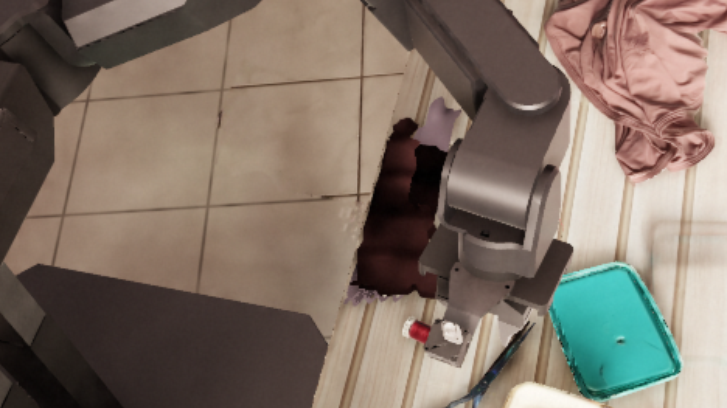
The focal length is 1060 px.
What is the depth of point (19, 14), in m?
0.968
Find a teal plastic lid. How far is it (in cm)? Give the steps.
Location: (633, 345)
Edges: (562, 348), (660, 310)
Span in pixels = √((660 − 562)² + (348 − 310)²) = 105 px
Actual span ≈ 9.6 cm
Depth = focal length × actual span ÷ span in pixels = 1060 × 9.6 ÷ 105 = 96.9 cm
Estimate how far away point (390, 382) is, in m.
0.993
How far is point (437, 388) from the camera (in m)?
0.982
